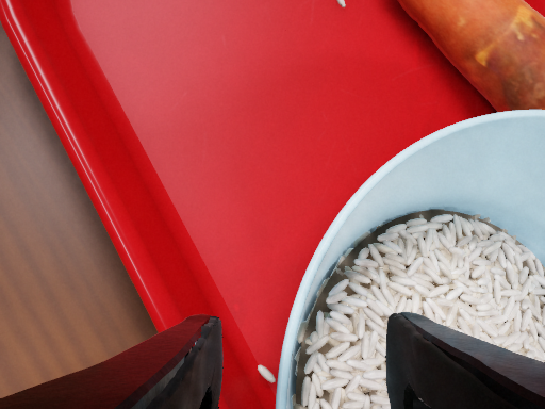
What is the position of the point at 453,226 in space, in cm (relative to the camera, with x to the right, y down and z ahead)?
(4.8, 0.6, 14.0)

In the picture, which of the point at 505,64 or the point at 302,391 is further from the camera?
the point at 505,64

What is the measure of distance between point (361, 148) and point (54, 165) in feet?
0.278

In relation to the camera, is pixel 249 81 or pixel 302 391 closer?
pixel 302 391

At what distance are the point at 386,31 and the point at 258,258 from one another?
82 mm

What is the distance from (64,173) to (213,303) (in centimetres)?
5.3

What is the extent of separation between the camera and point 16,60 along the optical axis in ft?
0.475

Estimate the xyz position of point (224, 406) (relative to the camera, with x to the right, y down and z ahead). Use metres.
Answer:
(-0.011, 0.045, 0.117)

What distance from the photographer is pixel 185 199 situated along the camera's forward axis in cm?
14.0

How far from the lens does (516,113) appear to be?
4.22 inches

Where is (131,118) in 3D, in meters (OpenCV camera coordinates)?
(-0.038, -0.023, 0.142)

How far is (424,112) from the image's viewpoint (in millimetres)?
160

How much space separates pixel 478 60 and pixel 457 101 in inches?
0.65

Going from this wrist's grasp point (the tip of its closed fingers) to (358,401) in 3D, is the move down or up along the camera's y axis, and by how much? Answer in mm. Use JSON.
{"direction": "down", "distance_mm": 19}

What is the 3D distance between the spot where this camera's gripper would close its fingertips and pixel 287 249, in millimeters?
55

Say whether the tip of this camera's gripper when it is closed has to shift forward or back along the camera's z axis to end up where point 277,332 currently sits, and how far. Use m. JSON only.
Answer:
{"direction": "forward", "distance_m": 0.048}

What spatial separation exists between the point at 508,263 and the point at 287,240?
5.9cm

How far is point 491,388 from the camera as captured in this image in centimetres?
5.1

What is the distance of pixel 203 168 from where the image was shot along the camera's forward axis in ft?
0.469

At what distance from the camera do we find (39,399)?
0.140 ft

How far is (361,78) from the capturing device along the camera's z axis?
15.8cm

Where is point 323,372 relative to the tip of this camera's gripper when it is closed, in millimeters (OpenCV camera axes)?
(6, 13, 31)

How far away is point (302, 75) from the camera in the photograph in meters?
0.155

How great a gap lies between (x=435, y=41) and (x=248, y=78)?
0.057 metres

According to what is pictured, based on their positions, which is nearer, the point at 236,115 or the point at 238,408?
the point at 238,408
